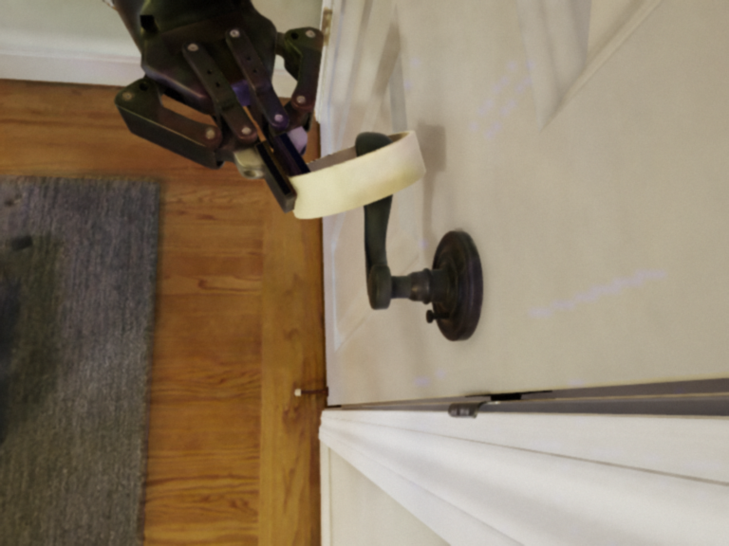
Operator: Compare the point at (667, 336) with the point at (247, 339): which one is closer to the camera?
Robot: point at (667, 336)
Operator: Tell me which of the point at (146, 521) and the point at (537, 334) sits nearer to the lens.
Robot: point at (537, 334)
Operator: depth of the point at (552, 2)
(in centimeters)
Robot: 18.9
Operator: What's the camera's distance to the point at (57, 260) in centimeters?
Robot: 109.5
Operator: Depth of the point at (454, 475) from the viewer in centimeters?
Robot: 24.1
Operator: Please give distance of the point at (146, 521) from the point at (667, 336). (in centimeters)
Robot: 114.5
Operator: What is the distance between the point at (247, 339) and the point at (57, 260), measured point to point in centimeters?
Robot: 49.5
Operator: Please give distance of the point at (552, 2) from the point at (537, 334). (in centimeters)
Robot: 13.9
